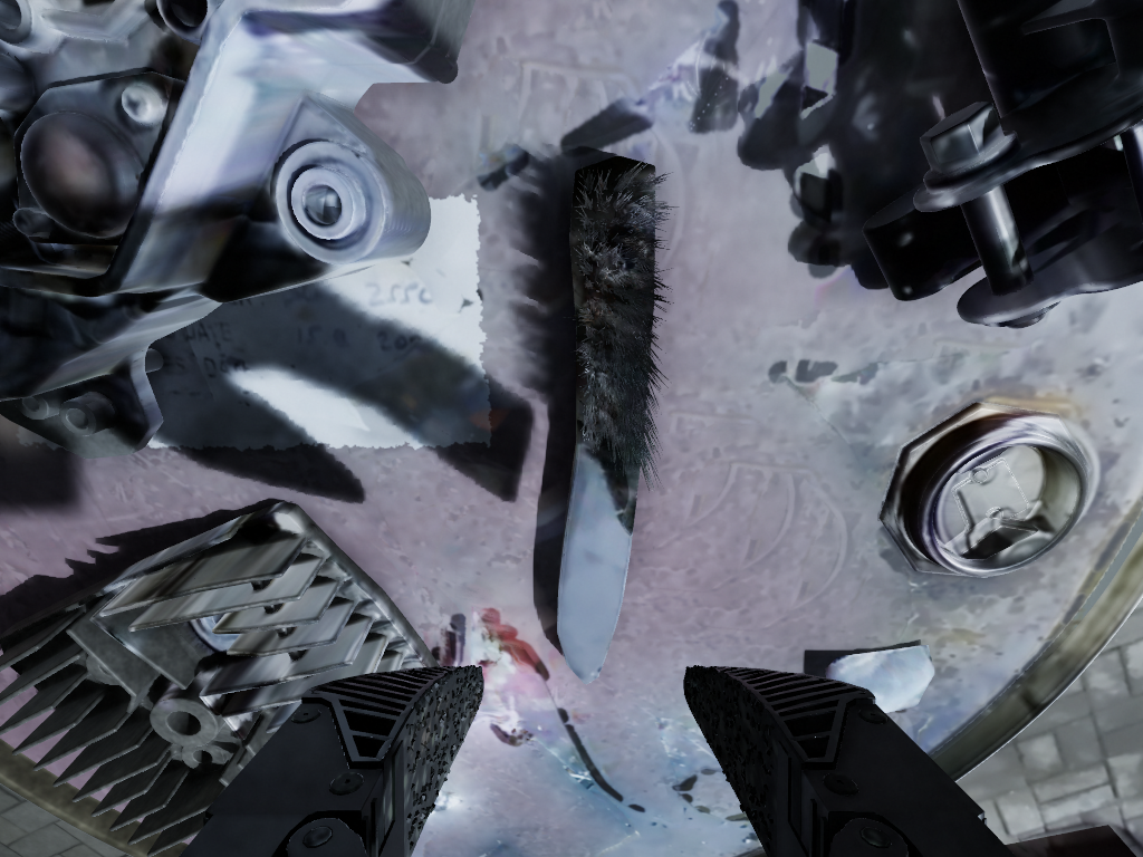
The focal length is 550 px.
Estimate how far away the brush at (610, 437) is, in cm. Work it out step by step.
True size ≈ 20.1 cm
Endpoints: (598, 677), (626, 157)
Size in the image = √((626 - 598)² + (677 - 157)²) = 521 px
Distance = focal length · true size / size in the image = 550 · 20.1 / 521 = 21.2 cm
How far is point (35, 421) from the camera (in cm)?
19.8
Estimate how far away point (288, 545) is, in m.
0.21
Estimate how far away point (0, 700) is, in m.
0.22
